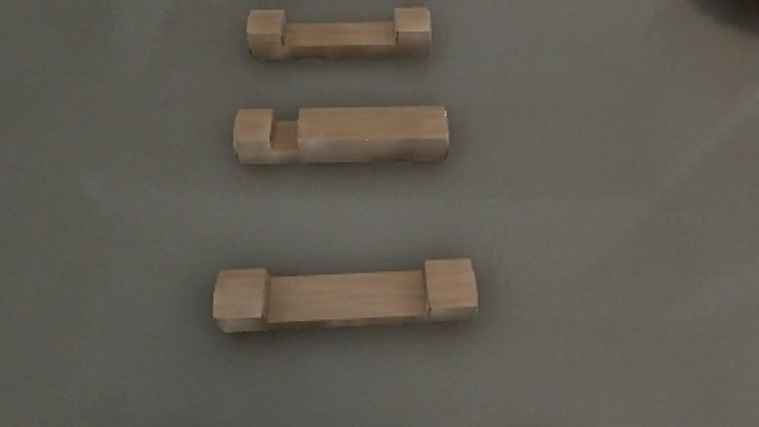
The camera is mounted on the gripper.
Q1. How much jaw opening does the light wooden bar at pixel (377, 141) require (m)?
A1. It's about 0.014 metres across.

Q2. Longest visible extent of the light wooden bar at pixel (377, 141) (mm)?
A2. I make the light wooden bar at pixel (377, 141) about 56 millimetres.

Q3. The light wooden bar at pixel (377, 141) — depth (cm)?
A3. Around 11.8 centimetres.

